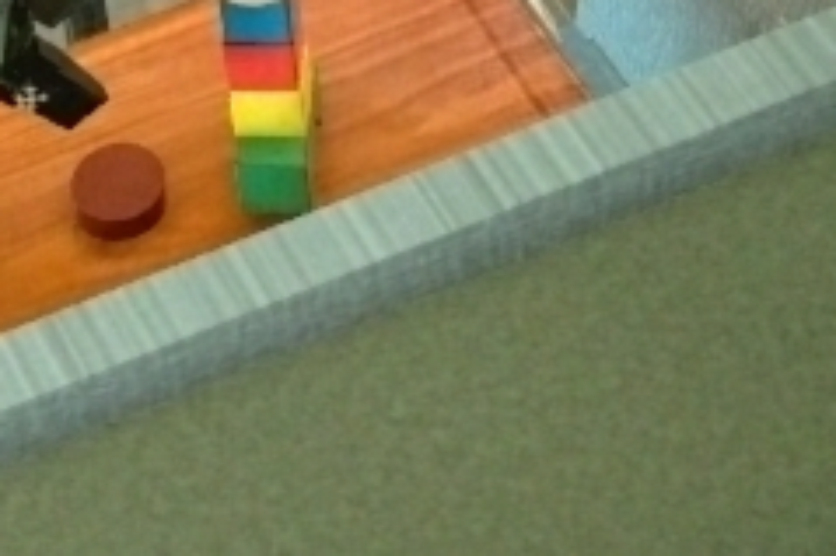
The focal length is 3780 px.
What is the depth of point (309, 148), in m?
1.609
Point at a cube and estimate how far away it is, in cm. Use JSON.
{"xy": [292, 113], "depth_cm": 159.9}
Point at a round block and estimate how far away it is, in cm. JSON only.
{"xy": [113, 211], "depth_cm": 161.9}
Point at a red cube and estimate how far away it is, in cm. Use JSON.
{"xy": [253, 57], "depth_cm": 157.8}
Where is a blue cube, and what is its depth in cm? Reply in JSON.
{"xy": [250, 26], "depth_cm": 156.6}
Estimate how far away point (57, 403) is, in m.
1.176
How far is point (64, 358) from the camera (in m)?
1.180
